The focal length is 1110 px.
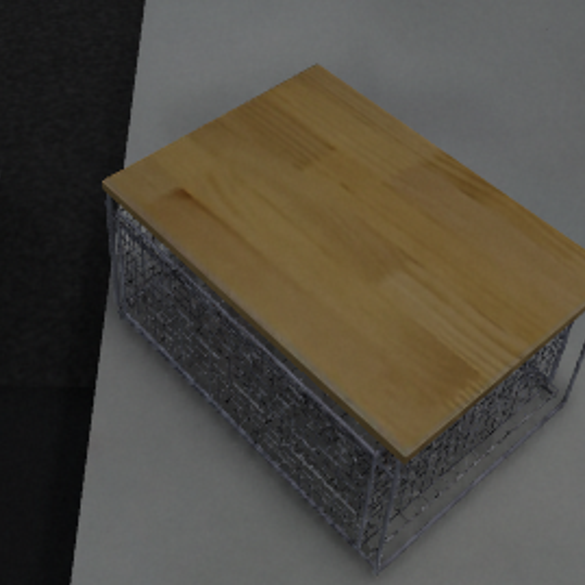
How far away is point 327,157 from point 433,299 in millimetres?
180

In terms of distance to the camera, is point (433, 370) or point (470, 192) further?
point (470, 192)

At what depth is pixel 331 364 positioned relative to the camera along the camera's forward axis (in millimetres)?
846

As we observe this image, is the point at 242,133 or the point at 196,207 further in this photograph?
the point at 242,133

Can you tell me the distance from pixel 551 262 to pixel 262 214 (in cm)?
24.4

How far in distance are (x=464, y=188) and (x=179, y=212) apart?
0.25m

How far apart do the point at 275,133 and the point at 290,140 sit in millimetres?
16

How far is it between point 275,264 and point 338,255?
0.175ft

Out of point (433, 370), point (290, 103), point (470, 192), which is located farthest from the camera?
point (290, 103)

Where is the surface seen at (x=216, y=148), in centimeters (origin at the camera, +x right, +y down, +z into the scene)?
(-6.8, -12.9, 99.2)

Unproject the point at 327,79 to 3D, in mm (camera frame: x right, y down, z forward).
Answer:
(34, -207, 1065)

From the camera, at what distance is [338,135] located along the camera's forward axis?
1.01m

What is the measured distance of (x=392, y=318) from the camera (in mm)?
878

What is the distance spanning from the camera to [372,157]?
3.267 feet

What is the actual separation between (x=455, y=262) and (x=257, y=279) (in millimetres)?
165

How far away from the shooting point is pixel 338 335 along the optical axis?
0.86 m

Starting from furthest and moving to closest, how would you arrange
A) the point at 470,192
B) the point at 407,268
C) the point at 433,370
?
the point at 470,192 > the point at 407,268 > the point at 433,370

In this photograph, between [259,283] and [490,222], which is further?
[490,222]

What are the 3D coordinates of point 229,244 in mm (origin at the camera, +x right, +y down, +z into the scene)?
(-52, -40, 918)

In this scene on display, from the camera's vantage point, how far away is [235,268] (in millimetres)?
902

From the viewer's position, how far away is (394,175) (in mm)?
983

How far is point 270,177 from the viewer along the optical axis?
0.97 metres

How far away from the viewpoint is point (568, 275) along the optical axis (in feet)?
3.01
